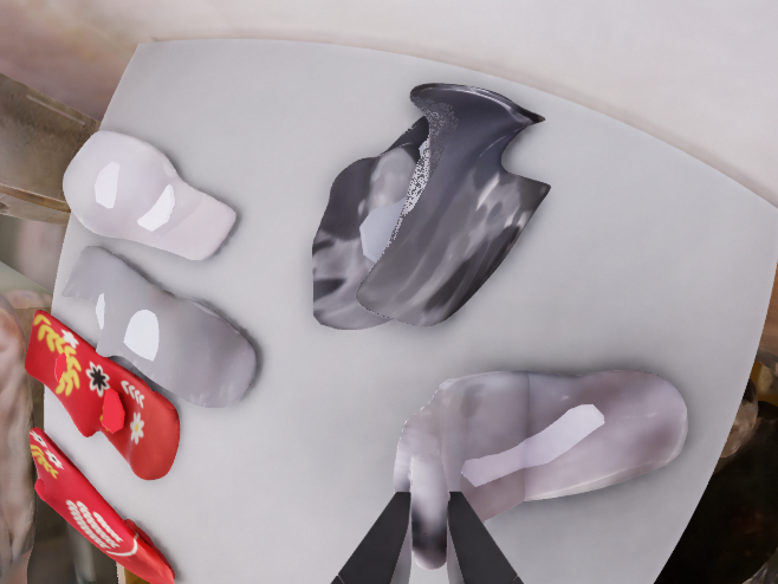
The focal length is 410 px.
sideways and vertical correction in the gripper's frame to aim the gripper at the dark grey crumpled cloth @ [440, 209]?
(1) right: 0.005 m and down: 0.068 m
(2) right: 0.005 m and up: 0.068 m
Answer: 2
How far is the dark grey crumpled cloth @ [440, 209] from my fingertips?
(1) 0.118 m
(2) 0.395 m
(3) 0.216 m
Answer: 1
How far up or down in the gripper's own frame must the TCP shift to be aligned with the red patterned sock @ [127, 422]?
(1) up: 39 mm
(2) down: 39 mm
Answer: 2
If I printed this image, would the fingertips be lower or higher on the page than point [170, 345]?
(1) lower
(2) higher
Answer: 1
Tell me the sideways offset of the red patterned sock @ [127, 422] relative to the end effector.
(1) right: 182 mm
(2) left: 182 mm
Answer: 2
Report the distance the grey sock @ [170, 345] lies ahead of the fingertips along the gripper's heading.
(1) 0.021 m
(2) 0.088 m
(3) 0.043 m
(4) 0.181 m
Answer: 2
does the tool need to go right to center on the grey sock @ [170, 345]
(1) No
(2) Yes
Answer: 1
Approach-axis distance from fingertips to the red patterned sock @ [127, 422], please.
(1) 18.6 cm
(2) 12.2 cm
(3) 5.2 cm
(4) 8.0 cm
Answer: 4
